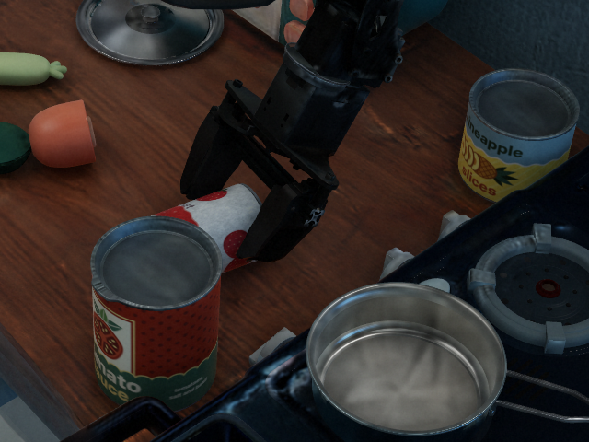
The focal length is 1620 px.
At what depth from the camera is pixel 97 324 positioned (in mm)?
830

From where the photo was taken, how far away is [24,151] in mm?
970

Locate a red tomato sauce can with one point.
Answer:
(151,348)

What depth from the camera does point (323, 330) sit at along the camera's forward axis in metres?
0.80

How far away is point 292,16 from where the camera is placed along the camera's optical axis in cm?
105.8

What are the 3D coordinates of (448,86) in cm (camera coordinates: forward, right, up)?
(106.7, 10.1, 8.9)

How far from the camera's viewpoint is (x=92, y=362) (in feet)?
2.87

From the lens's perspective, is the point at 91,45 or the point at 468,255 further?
the point at 91,45

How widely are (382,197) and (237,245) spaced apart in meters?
0.12

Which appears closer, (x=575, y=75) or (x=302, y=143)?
(x=302, y=143)

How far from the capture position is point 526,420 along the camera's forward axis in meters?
0.81

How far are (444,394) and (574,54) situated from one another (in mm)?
318

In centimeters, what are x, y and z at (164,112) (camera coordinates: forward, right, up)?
(102.9, -8.3, 6.9)

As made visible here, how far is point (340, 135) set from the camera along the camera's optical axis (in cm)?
90.3

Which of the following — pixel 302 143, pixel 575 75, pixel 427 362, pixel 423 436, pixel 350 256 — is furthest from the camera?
pixel 575 75

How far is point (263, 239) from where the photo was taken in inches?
34.59

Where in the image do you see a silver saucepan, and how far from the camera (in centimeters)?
(450, 349), 82.7 centimeters

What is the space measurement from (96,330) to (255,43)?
31.5 cm

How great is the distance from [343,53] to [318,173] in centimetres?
6.5
